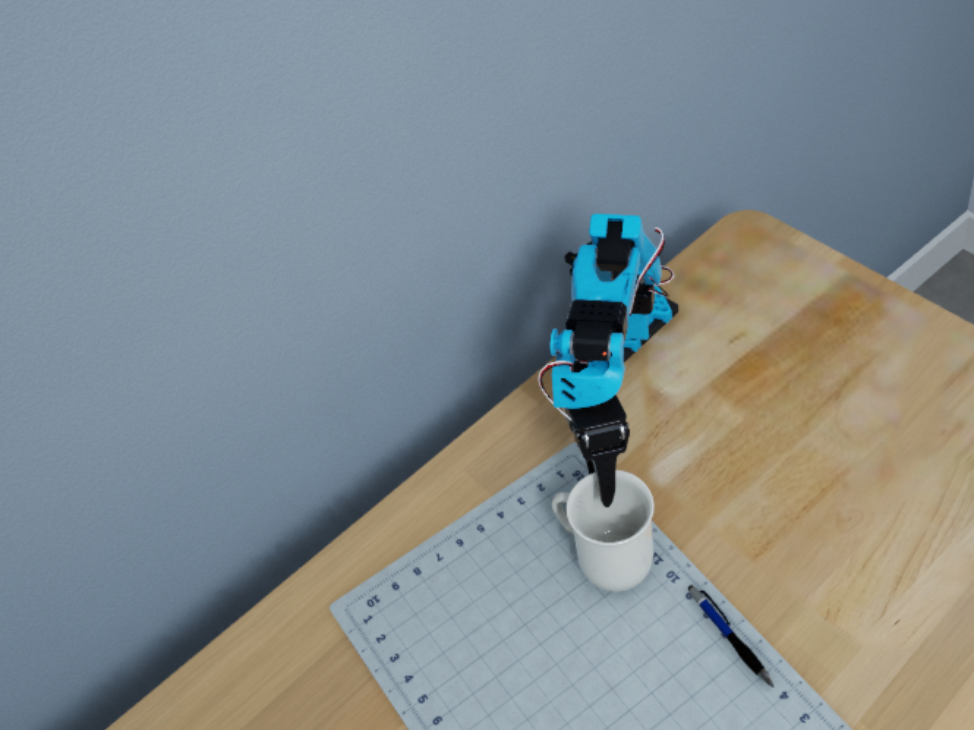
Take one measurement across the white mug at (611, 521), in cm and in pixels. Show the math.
Physical size ≈ 11.4 cm
Edge pixels: (589, 475), (641, 581)
Apparent size = √((641 − 589)² + (581 − 475)²) = 118 px
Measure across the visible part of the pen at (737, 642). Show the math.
Physical size ≈ 12.0 cm
Edge pixels: (691, 585), (773, 687)
Apparent size = √((773 − 691)² + (687 − 585)²) = 131 px
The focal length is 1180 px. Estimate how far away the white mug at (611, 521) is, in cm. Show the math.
Depth = focal length × physical size / apparent size = 1180 × 11.4 / 118 = 114.0 cm
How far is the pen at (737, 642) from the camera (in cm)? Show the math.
Depth = focal length × physical size / apparent size = 1180 × 12.0 / 131 = 108.1 cm
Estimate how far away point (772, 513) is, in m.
1.190
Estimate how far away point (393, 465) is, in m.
1.511
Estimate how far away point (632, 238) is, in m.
1.152
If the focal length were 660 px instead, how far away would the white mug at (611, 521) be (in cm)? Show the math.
Depth = focal length × physical size / apparent size = 660 × 11.4 / 118 = 63.8 cm
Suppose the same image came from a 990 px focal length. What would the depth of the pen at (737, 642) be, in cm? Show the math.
Depth = focal length × physical size / apparent size = 990 × 12.0 / 131 = 90.7 cm
